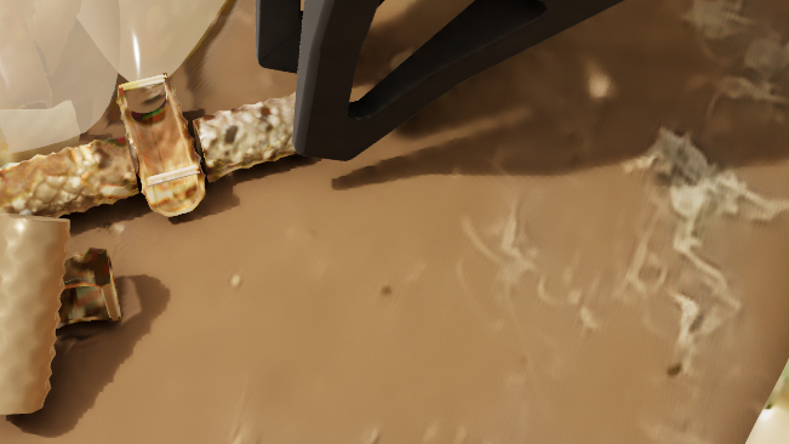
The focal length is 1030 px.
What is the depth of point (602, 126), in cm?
25.4
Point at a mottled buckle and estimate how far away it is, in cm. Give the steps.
Position in the image: (217, 131)
Edge pixels: (241, 105), (260, 162)
Size in pixels = √((260 − 241)² + (162 − 105)²) = 60 px
Real size ≈ 1.4 cm
Distance = focal length × real size / size in pixels = 1030 × 1.4 / 60 = 24.0 cm
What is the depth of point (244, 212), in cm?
23.4
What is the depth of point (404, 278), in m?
0.22
